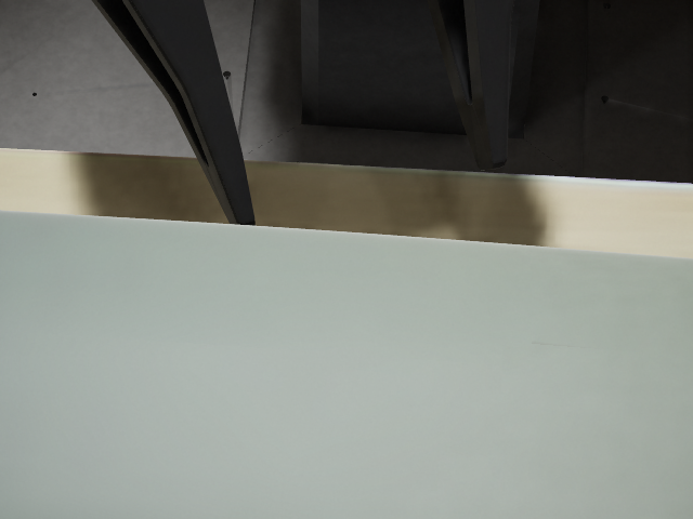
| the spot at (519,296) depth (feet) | 1.0 |
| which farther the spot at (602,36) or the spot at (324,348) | spot at (602,36) |
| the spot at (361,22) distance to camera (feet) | 4.0 |
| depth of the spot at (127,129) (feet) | 4.2 |
